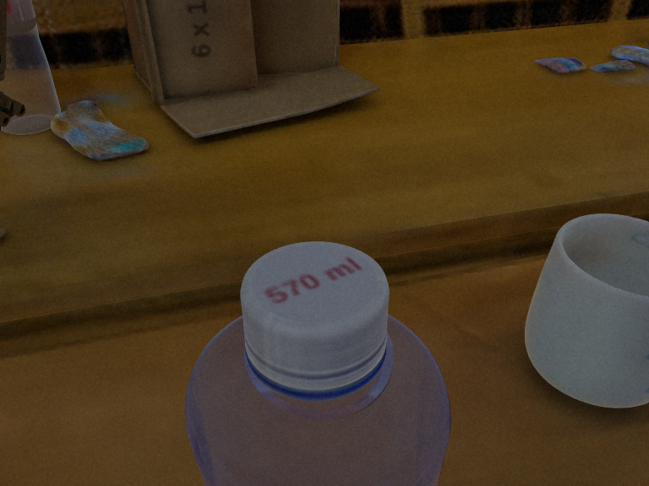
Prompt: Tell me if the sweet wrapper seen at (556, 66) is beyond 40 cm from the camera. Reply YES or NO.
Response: YES

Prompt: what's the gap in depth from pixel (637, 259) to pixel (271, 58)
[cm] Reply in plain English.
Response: Close to 31.7 cm.

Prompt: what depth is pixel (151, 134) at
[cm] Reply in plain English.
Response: It's 61.6 cm away.

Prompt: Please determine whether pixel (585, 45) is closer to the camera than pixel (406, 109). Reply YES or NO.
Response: NO

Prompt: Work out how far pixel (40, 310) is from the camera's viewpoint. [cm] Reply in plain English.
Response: Somewhere near 41.9 cm.

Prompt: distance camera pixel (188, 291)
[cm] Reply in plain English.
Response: The camera is 45.8 cm from pixel (188, 291).

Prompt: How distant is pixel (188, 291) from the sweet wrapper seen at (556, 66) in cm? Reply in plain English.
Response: Around 54.2 cm, point to point.

